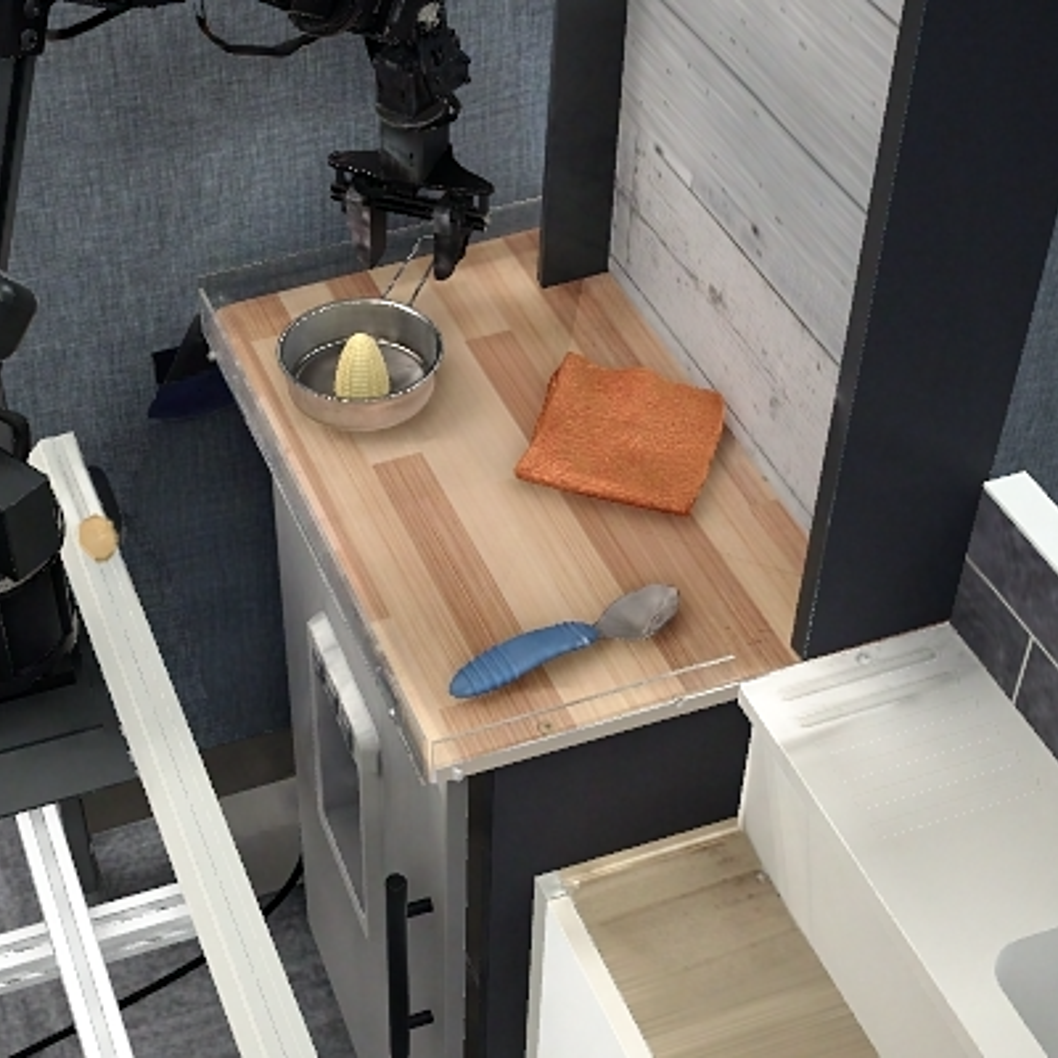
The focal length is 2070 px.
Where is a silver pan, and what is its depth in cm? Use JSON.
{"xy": [329, 334], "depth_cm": 123.3}
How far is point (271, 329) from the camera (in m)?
1.256
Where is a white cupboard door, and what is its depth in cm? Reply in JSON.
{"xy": [569, 995], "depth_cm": 108.4}
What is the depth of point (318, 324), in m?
1.225
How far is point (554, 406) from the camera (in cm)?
116.6
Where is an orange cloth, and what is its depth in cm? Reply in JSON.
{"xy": [583, 435], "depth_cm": 115.2}
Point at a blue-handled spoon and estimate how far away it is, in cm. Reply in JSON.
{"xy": [628, 609], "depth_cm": 106.6}
